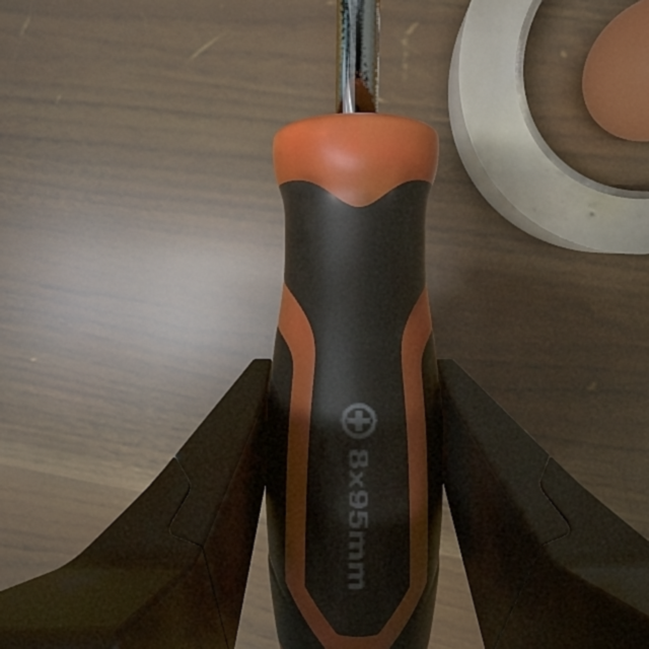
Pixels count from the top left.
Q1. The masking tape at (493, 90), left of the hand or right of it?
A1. right

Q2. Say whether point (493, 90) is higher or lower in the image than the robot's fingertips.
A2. higher

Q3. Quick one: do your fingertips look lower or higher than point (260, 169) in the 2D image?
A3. lower

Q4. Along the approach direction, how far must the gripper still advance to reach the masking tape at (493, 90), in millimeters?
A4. 85

